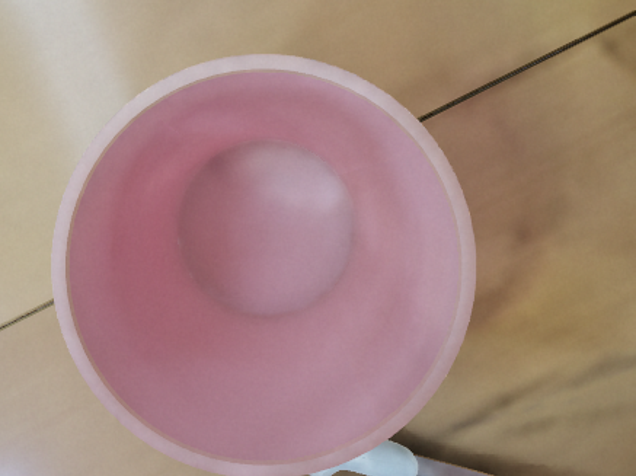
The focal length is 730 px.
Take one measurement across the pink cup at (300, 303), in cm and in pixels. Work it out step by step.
Real span ~ 7.6 cm
Edges: (113, 115), (413, 416)
Span in pixels = sqrt((413 - 113)**2 + (416 - 115)**2) = 425 px
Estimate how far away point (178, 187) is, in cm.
21.5
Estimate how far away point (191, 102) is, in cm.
14.6
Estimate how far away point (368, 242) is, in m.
0.207
